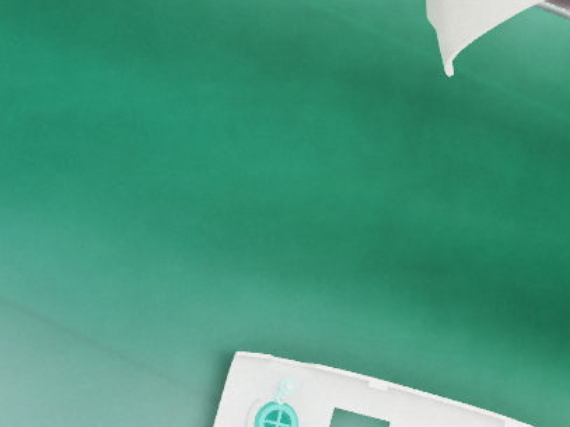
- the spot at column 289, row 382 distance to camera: 32.9 cm.
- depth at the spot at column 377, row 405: 33.9 cm.
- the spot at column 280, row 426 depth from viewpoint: 33.0 cm.
